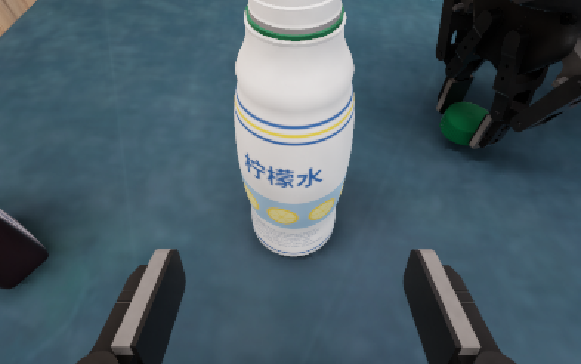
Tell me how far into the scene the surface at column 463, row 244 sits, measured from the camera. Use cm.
That's 25.9cm.
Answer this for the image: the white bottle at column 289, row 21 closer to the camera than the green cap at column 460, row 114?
Yes
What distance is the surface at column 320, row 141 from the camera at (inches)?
It's 5.8in away.
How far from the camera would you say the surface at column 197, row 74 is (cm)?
Around 38.1cm.
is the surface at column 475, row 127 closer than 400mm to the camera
Yes
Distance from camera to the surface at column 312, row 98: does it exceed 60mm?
Yes
